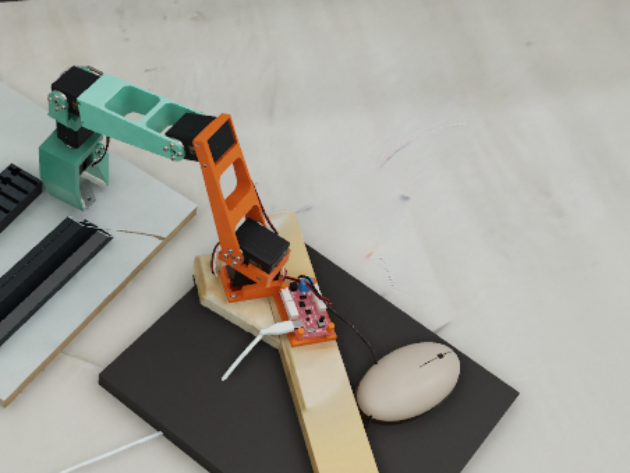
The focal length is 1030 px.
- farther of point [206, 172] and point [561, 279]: point [561, 279]
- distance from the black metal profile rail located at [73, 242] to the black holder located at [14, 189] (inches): 3.4
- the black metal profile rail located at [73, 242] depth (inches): 37.2
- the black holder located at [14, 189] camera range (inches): 38.3
